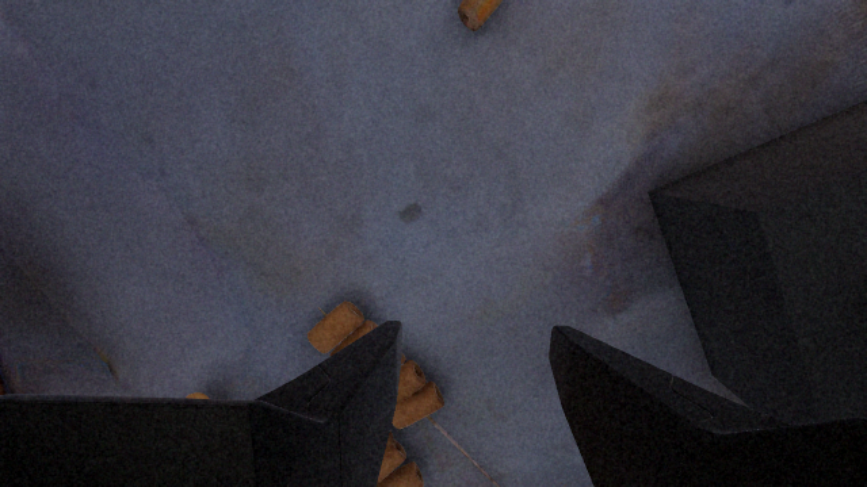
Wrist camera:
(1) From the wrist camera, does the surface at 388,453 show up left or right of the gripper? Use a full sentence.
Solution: In this image, the surface at 388,453 sits on the gripper's left.
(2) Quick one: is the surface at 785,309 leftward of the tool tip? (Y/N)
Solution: N
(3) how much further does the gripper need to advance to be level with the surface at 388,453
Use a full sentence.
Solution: To be level with the surface at 388,453, the gripper must still advance 139mm.
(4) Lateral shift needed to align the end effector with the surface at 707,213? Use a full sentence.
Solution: Measured left/right from the fingertips, the surface at 707,213 sits 124mm to the right.
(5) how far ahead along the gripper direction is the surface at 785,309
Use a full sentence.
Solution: The forward distance from the fingertips along the gripper's pointing direction to the surface at 785,309 is 63mm.
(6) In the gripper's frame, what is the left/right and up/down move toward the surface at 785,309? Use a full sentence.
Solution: In the end effector's frame, pointing the fingers straight at the surface at 785,309 calls for a shift of 139mm to the right and 18mm down.
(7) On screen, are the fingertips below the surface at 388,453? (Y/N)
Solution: N.
